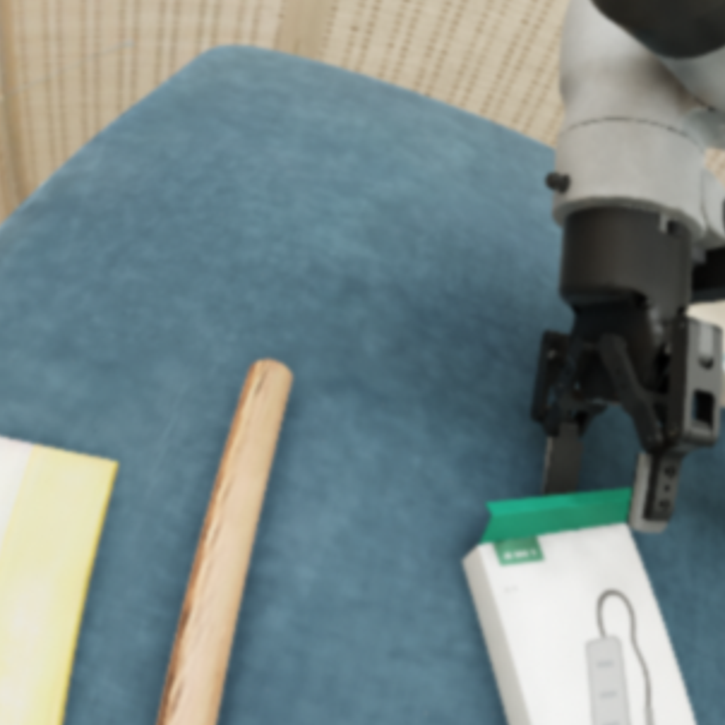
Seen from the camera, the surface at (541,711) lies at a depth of 249 mm.
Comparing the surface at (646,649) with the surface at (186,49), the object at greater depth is the surface at (186,49).
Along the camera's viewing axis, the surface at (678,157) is 280 mm out.
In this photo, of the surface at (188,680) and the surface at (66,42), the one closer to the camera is the surface at (188,680).
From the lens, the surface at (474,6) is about 873 mm away.
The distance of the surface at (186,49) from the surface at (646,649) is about 1032 mm.
